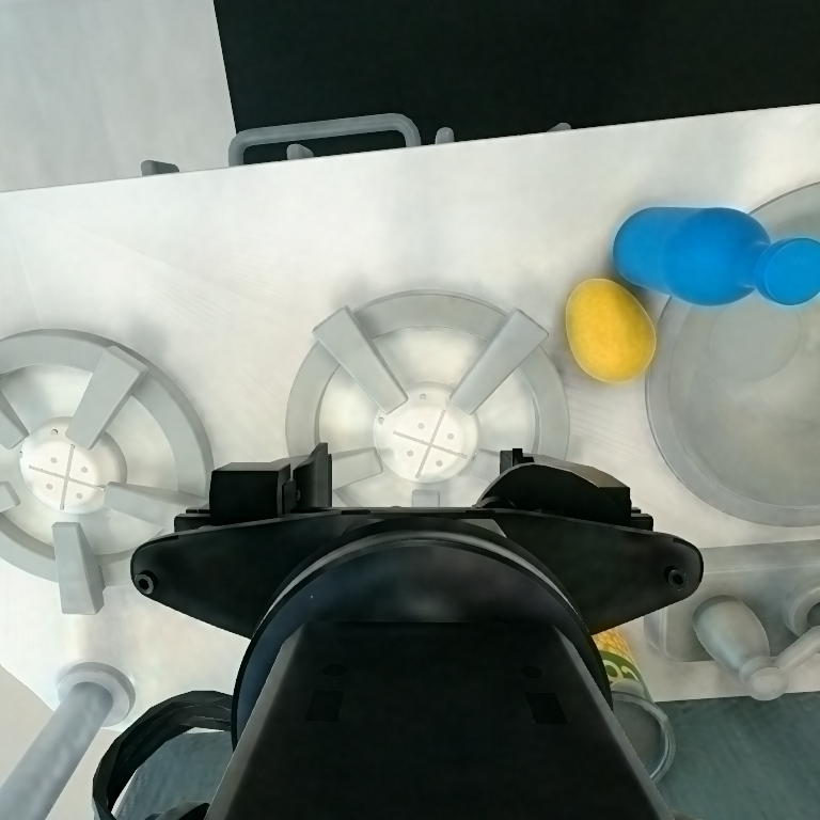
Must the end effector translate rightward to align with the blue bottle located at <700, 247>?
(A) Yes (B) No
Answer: (A) Yes
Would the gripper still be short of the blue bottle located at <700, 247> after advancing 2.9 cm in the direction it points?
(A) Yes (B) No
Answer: (B) No
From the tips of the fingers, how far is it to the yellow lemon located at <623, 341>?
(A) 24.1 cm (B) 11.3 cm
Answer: (B) 11.3 cm
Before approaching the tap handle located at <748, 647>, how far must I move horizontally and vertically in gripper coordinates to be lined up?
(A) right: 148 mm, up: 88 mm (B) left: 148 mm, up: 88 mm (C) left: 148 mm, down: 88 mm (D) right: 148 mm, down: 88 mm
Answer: (D) right: 148 mm, down: 88 mm
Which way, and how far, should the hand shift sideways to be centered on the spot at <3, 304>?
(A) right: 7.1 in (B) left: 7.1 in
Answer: (B) left: 7.1 in
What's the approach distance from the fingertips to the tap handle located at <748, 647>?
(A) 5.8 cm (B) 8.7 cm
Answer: (B) 8.7 cm
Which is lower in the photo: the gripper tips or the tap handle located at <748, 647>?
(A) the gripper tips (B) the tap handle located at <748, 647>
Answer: (B) the tap handle located at <748, 647>
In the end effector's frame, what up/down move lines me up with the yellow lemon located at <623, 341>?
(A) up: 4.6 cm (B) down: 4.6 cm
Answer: (A) up: 4.6 cm
